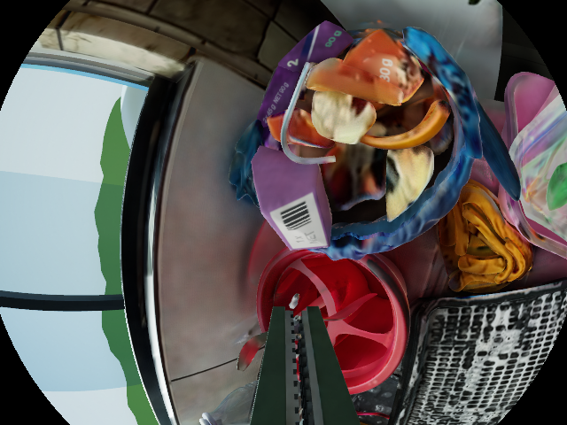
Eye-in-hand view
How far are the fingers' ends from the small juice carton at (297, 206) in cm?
6.6 centimetres
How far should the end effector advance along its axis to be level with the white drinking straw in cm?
8.0 centimetres
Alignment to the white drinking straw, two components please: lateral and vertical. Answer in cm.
left 0.3 centimetres; up 7.7 centimetres
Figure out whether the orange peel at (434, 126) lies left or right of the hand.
right
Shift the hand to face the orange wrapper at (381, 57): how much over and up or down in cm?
right 6.4 centimetres; up 14.7 centimetres
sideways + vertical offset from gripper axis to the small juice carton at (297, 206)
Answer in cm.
right 0.3 centimetres; up 4.1 centimetres
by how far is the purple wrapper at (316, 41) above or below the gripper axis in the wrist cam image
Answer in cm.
up 17.2 centimetres
